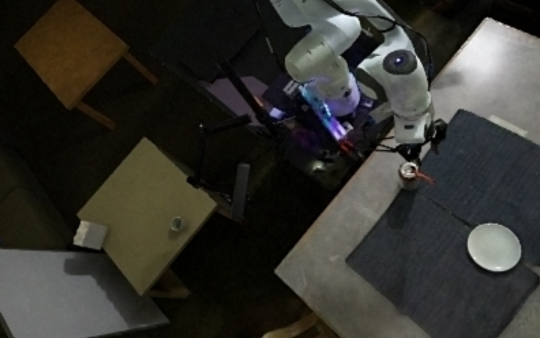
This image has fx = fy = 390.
(1) Tell me how far into the scene the dark grey placemat at 390,258 sits, measured from the camera.
[a] 1.26 m
[b] 2.56 m
Solution: [a]
(2) How far are the whiteboard at 89,293 and the dark grey placemat at 390,258 from each other?
[a] 4.57 m
[b] 2.61 m
[c] 1.50 m
Solution: [c]
(3) Quick check: how far is the dark blue-grey cloth at 533,203 from the white plate at 497,244?
[a] 0.17 m
[b] 0.02 m
[c] 0.04 m
[d] 0.08 m
Solution: [a]
(4) Give me the depth of the spot at 371,71.
[a] 0.87 m
[b] 1.89 m
[c] 4.08 m
[d] 0.40 m
Solution: [a]
(5) I'm trying to figure out if the whiteboard at 89,293 or the white plate at 497,244 is closer to the camera. Which?
[a] the white plate
[b] the whiteboard
Solution: [a]
(6) quick check: the dark blue-grey cloth at 533,203 or the spot at 38,290 closer to cam?
[a] the dark blue-grey cloth at 533,203
[b] the spot at 38,290
Solution: [a]
(7) What distance separates the spot at 330,171 from the camera?
[a] 2.03 m
[b] 1.44 m
Solution: [b]
